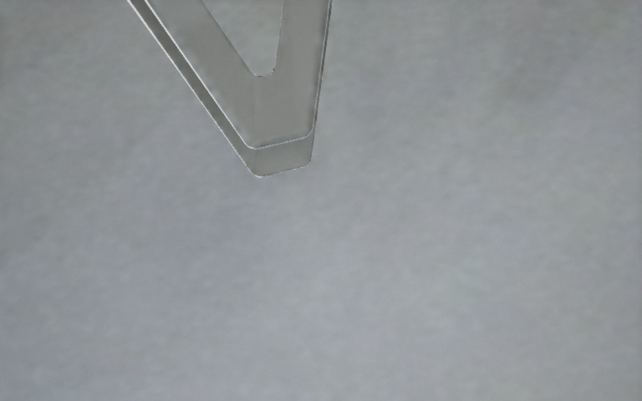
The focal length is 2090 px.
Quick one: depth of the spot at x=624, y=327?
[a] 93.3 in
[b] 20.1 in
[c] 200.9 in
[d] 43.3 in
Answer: b
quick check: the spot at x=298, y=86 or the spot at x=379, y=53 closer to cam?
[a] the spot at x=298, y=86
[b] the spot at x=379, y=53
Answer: a
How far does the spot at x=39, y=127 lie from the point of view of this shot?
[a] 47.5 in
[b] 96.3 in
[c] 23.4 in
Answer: c
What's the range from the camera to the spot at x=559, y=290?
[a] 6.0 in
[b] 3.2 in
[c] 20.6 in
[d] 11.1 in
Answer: c
